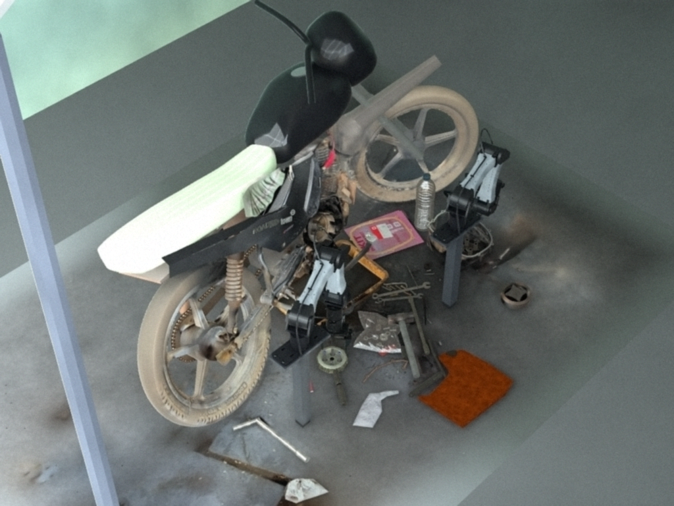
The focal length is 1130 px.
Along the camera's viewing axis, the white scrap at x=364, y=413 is 405cm out.
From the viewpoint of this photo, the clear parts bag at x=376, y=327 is 432cm away.
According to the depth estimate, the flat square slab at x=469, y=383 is 415cm from the camera.
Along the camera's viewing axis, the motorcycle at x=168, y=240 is 356cm out.
